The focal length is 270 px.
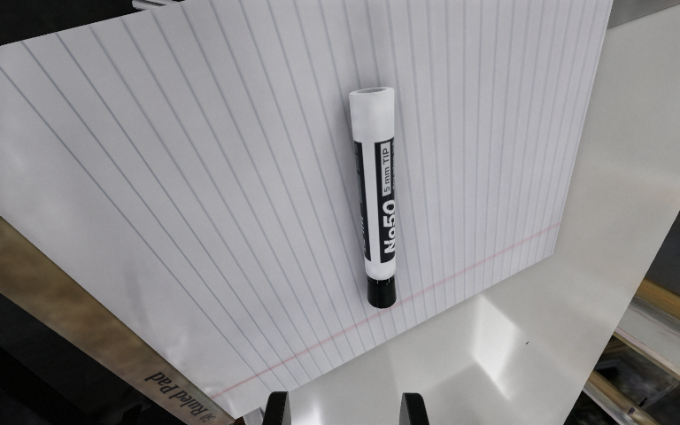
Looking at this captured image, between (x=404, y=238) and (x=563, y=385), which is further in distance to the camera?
(x=563, y=385)

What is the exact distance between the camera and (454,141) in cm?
13.9

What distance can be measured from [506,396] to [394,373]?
25.9 centimetres

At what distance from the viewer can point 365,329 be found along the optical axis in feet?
0.611

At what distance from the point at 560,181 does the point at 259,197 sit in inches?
7.87

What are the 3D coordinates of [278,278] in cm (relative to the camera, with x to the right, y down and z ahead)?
(-3.2, 3.5, 14.1)

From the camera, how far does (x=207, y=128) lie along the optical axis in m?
0.099

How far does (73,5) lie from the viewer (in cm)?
77.5

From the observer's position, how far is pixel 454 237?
174 mm

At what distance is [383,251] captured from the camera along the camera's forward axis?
0.135m

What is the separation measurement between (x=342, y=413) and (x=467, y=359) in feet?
0.455

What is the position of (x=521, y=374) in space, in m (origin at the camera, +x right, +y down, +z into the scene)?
(0.245, 0.219, 0.360)

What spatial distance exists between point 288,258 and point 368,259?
4.2 cm

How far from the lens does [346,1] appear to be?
9.6 cm

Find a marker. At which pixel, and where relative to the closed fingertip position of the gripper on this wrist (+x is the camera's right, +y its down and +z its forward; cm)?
(370, 158), offset (1.1, -9.7, 0.5)

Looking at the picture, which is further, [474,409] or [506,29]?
[474,409]

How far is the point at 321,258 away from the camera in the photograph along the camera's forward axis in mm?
145

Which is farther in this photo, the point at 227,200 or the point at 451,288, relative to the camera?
the point at 451,288
